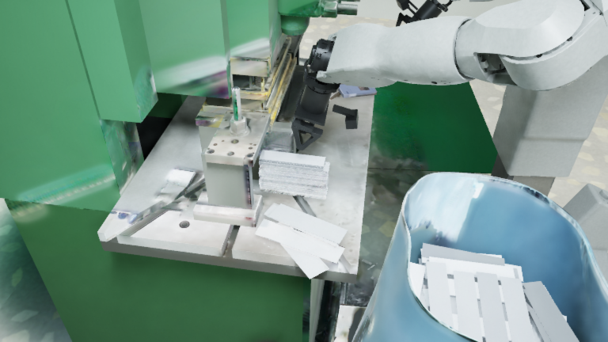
distance from camera to the loose grey strips located at (287, 212)?
=> Approximately 117.8 centimetres.
If I'm looking through this camera, how far away is point (397, 156)?
=> Approximately 263.9 centimetres.
Is the camera more than 500 centimetres away from point (435, 142)?
=> Nope.
Depth to the grey strip located at (522, 328), please.
=> Approximately 82.4 centimetres.
What's the distance to point (454, 241) from the camera position?
=> Approximately 100.9 centimetres.
Please verify whether the lens is less than 30 centimetres from point (524, 72).
=> Nope.
is point (389, 304) closer than 200 centimetres to the camera
=> Yep.
What's the camera's distance to point (304, 264)?
=> Approximately 106.1 centimetres.
